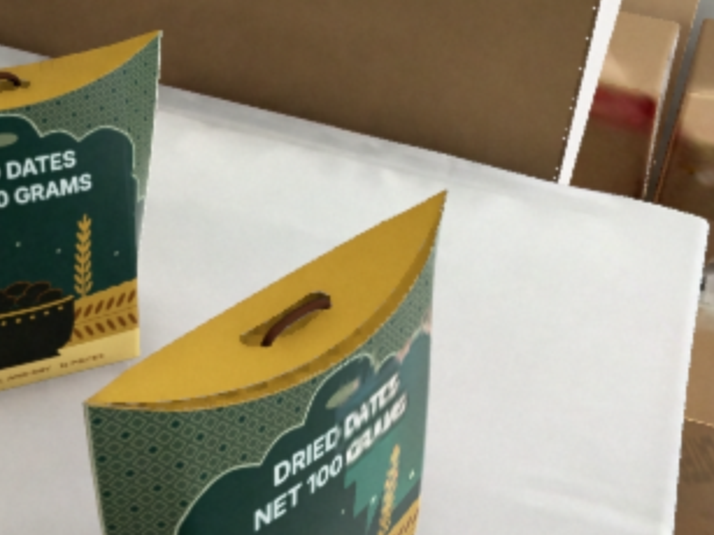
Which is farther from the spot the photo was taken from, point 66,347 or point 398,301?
point 66,347
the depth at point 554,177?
688 mm
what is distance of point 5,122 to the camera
390 mm
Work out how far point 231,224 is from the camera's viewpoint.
585 mm
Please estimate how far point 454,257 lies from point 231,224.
126 mm
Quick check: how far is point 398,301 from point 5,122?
182 mm
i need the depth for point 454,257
579 mm
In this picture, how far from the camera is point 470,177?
658 mm
